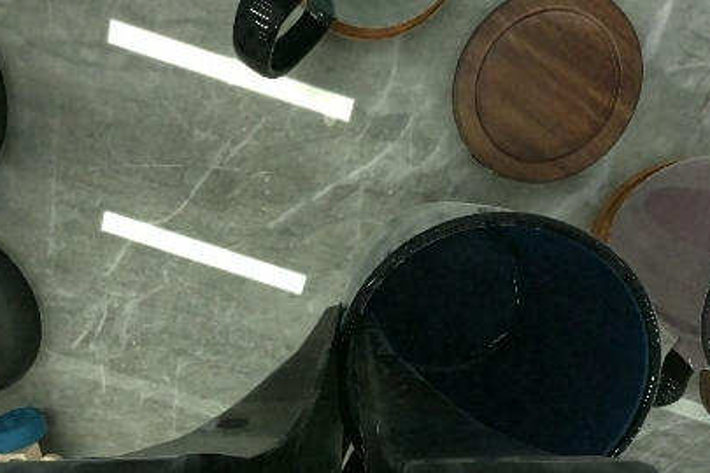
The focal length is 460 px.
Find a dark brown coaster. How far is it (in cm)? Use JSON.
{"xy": [546, 62], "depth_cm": 22.2}
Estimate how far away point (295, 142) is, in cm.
24.3
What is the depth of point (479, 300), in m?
0.199
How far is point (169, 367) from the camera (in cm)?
28.8
